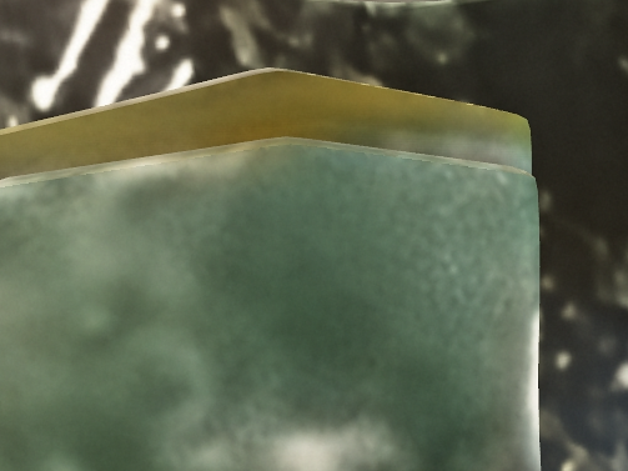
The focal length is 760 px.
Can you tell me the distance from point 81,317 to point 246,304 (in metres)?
0.02

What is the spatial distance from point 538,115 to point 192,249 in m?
0.11

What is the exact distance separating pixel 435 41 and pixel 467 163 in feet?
0.27

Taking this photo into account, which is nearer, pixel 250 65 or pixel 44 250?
pixel 44 250

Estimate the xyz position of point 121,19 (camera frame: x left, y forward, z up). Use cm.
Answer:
(4.0, 15.8, 4.5)

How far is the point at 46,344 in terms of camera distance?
3.19 inches

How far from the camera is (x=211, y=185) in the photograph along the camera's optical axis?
3.36 inches

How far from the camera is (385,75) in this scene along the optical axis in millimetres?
166

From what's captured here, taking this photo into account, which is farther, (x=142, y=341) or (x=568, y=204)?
(x=568, y=204)

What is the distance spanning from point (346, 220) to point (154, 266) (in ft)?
0.07

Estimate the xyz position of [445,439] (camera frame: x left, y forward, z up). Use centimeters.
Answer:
(-1.5, 9.0, -2.4)

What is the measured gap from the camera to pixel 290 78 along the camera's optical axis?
0.09m

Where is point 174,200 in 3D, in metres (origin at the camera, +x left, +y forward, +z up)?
(0.016, 0.084, 0.004)

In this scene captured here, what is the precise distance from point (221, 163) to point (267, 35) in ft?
0.27

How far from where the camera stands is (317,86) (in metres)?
0.10

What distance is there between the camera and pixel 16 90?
15.4 cm

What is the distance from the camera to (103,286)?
0.269 ft

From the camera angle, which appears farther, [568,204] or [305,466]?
[568,204]

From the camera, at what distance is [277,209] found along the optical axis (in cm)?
8.6

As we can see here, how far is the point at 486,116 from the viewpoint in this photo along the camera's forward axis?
0.10m

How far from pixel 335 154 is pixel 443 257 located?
0.058 feet
